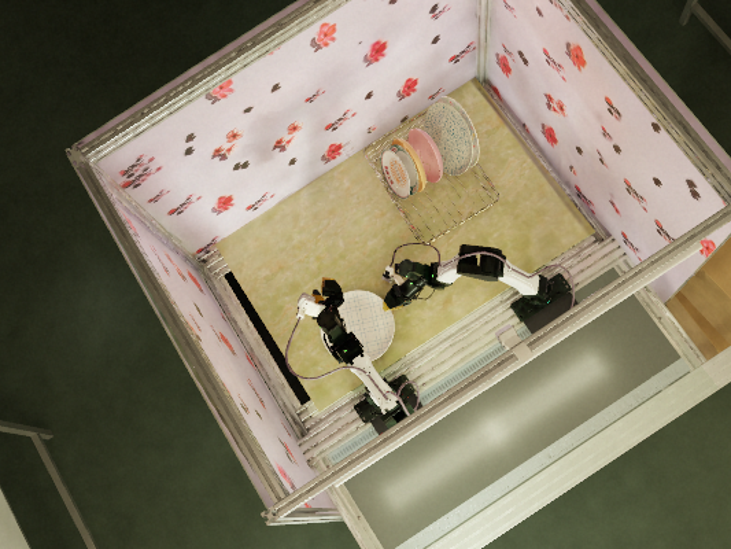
**What's the camera depth reading for the small white plate at (403, 185)?**
3.09 meters.

**what is distance between the spot at pixel (70, 320) and the small white plate at (403, 185)**
1.78 meters.

**From this vantage point, how far off is the spot at pixel (158, 533)?**
3.74 meters.

